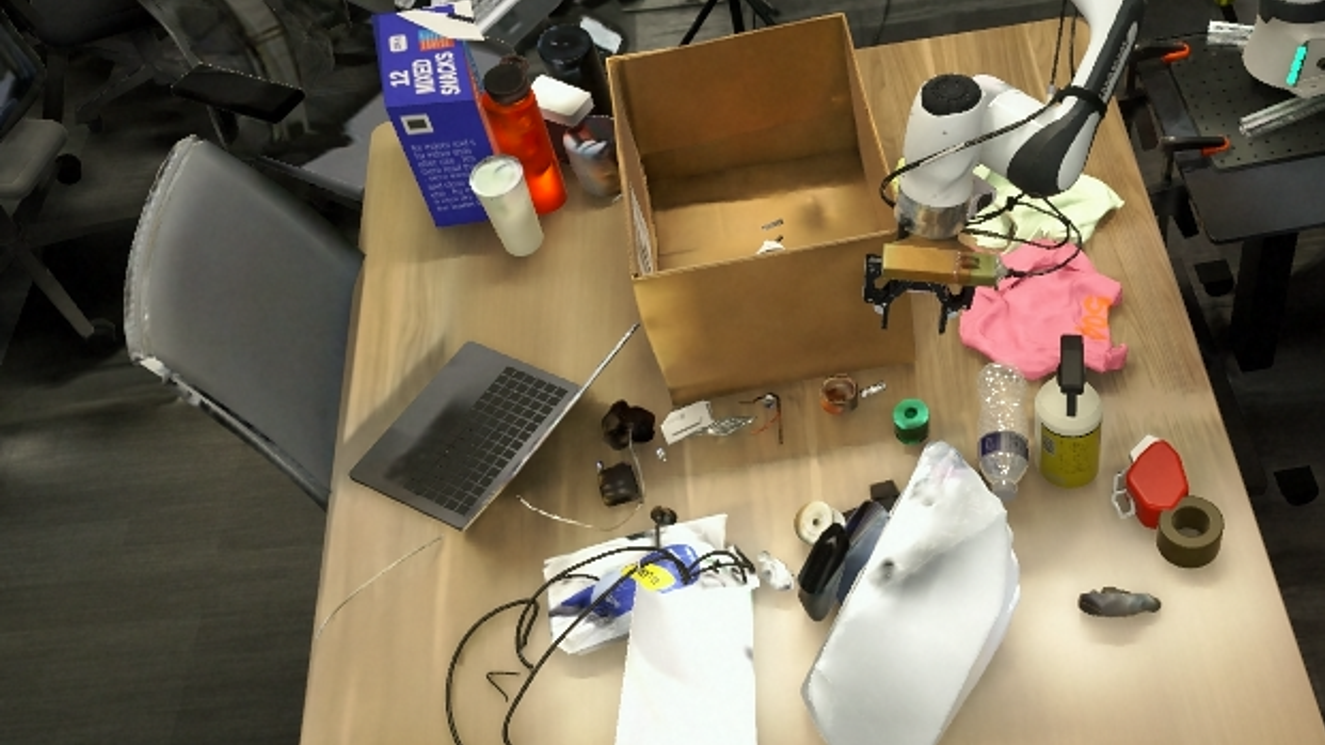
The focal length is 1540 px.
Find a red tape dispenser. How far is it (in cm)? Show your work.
Pixel: (1155, 477)
Opposite edges: (1131, 466), (1218, 553)
Span in the image = sqrt((1218 - 1131)^2 + (553 - 466)^2) = 123 px
True span: about 15.5 cm
Depth = focal length * true span / span in the image = 1540 * 15.5 / 123 = 194.1 cm
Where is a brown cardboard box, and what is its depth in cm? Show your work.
Pixel: (679, 120)
Opposite edges: (725, 36), (789, 384)
Span in the image = sqrt((789 - 725)^2 + (384 - 36)^2) = 354 px
True span: about 53.2 cm
Depth = focal length * true span / span in the image = 1540 * 53.2 / 354 = 231.4 cm
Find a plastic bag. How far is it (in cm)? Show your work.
Pixel: (954, 617)
Opposite edges: (826, 744), (983, 482)
Span in the image = sqrt((983 - 826)^2 + (744 - 482)^2) = 305 px
True span: about 35.0 cm
Depth = focal length * true span / span in the image = 1540 * 35.0 / 305 = 176.7 cm
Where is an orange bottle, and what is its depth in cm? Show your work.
Pixel: (502, 80)
Opposite edges: (499, 63), (544, 213)
Span in the image = sqrt((544 - 499)^2 + (213 - 63)^2) = 157 px
True span: about 25.2 cm
Depth = focal length * true span / span in the image = 1540 * 25.2 / 157 = 247.2 cm
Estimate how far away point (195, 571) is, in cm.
295.7
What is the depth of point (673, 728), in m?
1.79
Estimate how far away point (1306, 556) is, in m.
2.71
